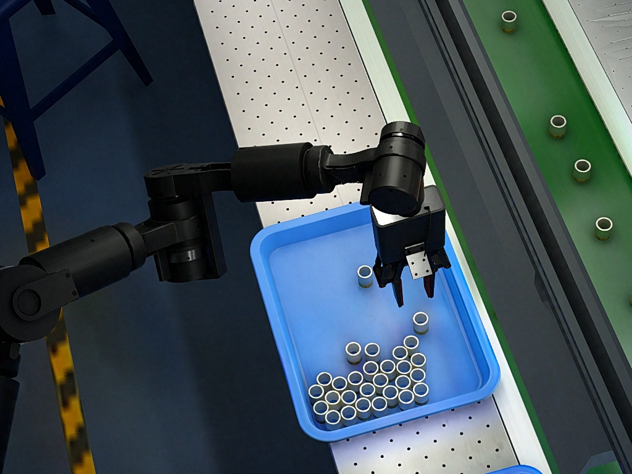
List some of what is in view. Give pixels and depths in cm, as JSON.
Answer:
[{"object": "sleeve", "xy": [421, 315], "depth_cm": 206.2}]

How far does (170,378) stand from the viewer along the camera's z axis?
2.888m

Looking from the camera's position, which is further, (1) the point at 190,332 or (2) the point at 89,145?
(2) the point at 89,145

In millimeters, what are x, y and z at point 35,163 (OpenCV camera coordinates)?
(-644, -169, 3166)

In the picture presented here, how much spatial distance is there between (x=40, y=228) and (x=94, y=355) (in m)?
0.367

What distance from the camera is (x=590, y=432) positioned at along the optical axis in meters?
1.146

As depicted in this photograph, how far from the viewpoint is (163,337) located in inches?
115.88

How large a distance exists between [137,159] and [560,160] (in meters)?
1.263

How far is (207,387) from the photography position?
2868mm

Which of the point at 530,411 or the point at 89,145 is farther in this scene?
the point at 89,145

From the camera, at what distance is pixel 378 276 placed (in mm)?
1942

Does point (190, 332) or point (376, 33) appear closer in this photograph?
point (376, 33)

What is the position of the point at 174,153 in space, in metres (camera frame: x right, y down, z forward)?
(-0.330, -0.195, 3.212)

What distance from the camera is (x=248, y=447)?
278.6cm

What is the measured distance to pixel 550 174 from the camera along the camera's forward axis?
2233 mm

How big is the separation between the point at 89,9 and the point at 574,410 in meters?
2.313

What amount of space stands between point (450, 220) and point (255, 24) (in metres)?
0.537

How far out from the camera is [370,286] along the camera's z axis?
2.124 meters
